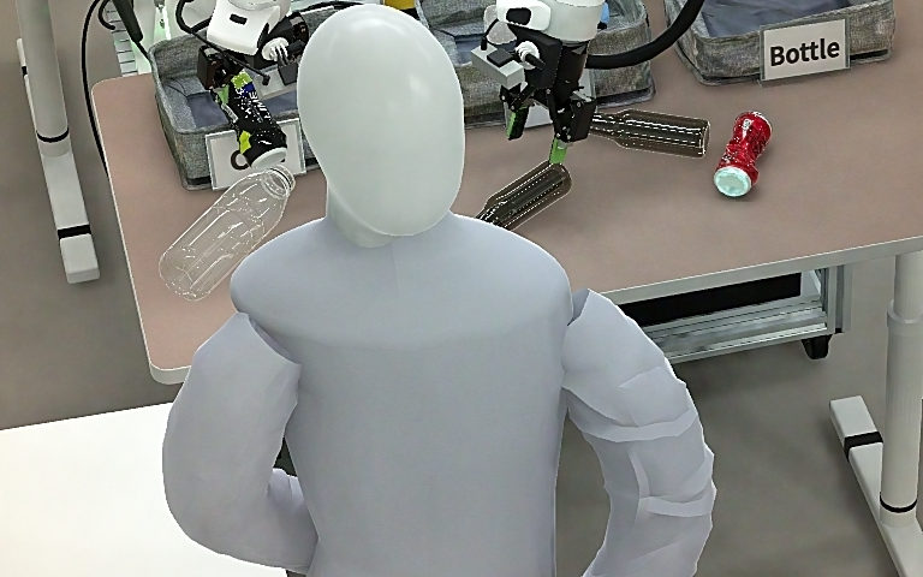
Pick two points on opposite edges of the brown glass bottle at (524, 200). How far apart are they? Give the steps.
Actual size ≈ 5.2 cm
Edges: (512, 181), (534, 215)
Size in pixels = √((534 − 512)² + (215 − 181)²) = 40 px
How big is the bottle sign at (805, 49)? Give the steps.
Actual size ≈ 12.5 cm
Edges: (759, 56), (849, 44)
Size in pixels = √((849 − 759)² + (56 − 44)²) = 91 px
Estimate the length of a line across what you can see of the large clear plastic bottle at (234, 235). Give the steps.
Actual size ≈ 7.5 cm
Edges: (208, 209), (250, 251)
Size in pixels = √((250 − 208)² + (251 − 209)²) = 59 px
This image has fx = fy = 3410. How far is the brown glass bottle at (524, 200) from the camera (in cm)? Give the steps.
Depth = focal length × actual size ÷ size in pixels = 3410 × 5.2 ÷ 40 = 443.3 cm
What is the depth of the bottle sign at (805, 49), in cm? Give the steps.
Depth = focal length × actual size ÷ size in pixels = 3410 × 12.5 ÷ 91 = 468.4 cm
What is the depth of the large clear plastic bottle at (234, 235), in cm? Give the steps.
Depth = focal length × actual size ÷ size in pixels = 3410 × 7.5 ÷ 59 = 433.5 cm
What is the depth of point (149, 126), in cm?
457.4
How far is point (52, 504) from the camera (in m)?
4.044
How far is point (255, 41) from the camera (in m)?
4.134
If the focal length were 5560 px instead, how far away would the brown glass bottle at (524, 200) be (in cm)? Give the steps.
Depth = focal length × actual size ÷ size in pixels = 5560 × 5.2 ÷ 40 = 722.8 cm
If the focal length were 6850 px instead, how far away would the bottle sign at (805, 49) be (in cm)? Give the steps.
Depth = focal length × actual size ÷ size in pixels = 6850 × 12.5 ÷ 91 = 940.9 cm
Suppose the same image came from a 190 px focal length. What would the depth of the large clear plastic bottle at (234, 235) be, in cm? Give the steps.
Depth = focal length × actual size ÷ size in pixels = 190 × 7.5 ÷ 59 = 24.2 cm
